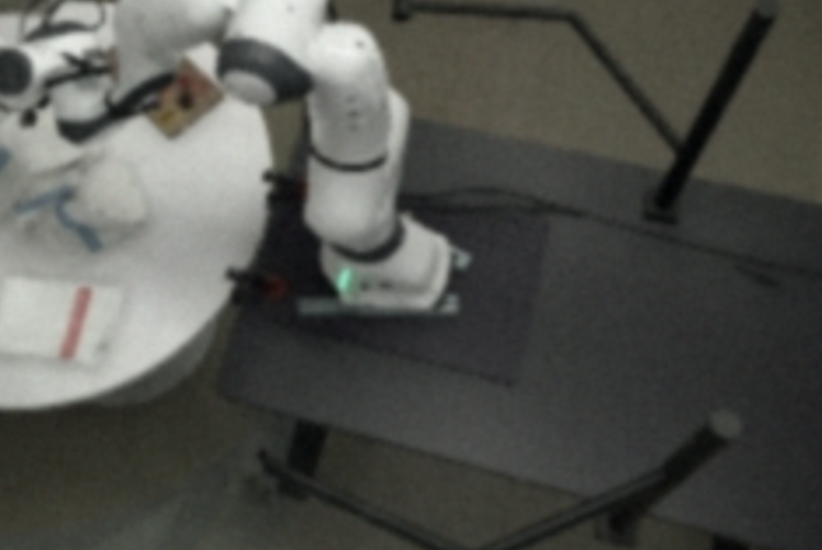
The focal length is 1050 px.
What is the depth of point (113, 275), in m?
2.029
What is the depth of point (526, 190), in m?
1.944
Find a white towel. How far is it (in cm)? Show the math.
Position in the image: (64, 204)
Edge pixels: (38, 227), (132, 180)
Size in the image = sqrt((132 - 38)^2 + (227 - 180)^2) = 105 px
Real size: about 20.5 cm
Distance = focal length * real size / size in the image = 1050 * 20.5 / 105 = 205.0 cm
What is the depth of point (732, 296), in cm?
181.9
